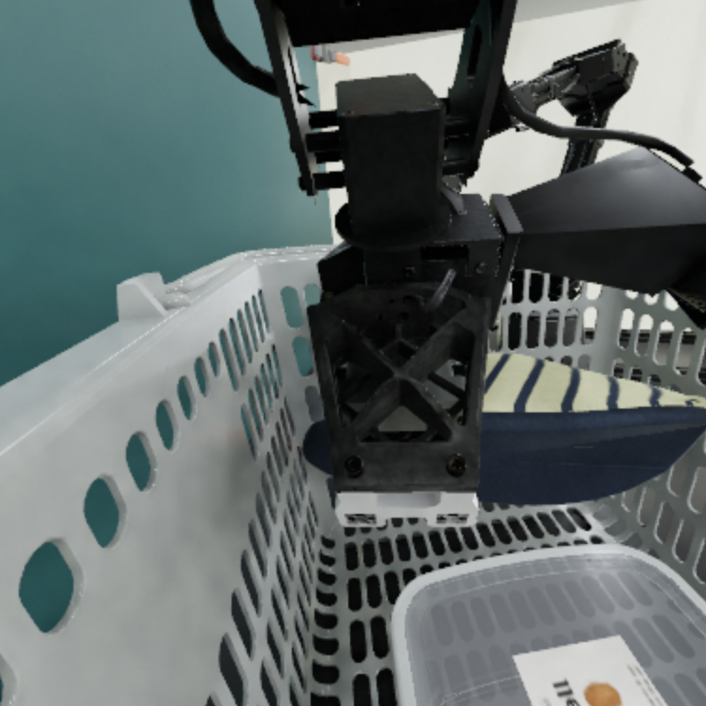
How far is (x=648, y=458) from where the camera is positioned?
22.4 centimetres

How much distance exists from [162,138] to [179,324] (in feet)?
1.029

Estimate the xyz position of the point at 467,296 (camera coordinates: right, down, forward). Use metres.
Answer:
(0.042, -0.022, 0.123)

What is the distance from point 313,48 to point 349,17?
0.723 meters

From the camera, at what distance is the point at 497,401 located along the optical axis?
0.198 m

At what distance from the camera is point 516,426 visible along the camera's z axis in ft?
0.627

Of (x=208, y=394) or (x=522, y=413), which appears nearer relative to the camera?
(x=208, y=394)

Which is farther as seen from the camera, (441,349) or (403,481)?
(441,349)

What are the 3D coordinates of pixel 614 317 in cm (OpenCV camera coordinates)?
(22.0, -3.3, 28.1)

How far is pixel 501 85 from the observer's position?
3.20 inches

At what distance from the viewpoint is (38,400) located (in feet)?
0.258

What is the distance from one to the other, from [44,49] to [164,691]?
0.374 m

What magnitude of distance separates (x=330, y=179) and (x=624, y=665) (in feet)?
0.758

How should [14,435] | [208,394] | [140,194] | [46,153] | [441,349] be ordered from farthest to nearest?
[140,194]
[46,153]
[208,394]
[441,349]
[14,435]

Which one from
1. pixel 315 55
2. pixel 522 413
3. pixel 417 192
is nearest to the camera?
pixel 417 192

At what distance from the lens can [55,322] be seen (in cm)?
27.5

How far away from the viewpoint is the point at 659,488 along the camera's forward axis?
0.855ft

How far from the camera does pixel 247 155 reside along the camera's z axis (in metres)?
0.458

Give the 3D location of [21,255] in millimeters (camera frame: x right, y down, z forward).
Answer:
(-224, -70, 250)

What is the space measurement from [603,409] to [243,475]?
183 millimetres

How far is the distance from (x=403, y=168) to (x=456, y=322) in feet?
0.175

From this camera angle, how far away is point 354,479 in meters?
0.105

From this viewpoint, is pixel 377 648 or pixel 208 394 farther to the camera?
pixel 377 648
